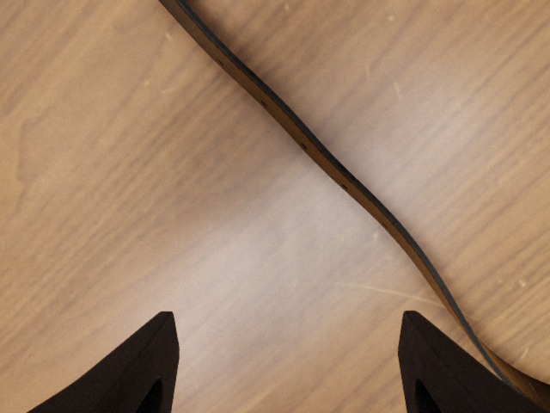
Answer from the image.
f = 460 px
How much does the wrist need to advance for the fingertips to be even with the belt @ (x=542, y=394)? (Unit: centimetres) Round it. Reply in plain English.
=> Projected onto the approach axis, the distance from the fingertips to the belt @ (x=542, y=394) comes to 7cm.
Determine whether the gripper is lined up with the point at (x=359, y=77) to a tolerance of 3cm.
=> No
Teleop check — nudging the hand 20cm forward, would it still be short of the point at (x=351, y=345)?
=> No
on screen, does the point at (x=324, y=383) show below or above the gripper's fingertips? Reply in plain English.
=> In the picture, the point at (x=324, y=383) is below the gripper's fingertips.
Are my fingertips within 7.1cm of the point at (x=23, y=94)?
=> No
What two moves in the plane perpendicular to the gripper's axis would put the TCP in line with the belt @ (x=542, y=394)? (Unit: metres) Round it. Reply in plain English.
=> To line the gripper up with the belt @ (x=542, y=394) in its own frame, it should move 0.12m right and 0.10m down.
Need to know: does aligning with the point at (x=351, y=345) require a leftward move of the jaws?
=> No
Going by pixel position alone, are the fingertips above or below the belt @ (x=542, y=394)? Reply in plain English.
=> In the picture, the fingertips are above the belt @ (x=542, y=394).
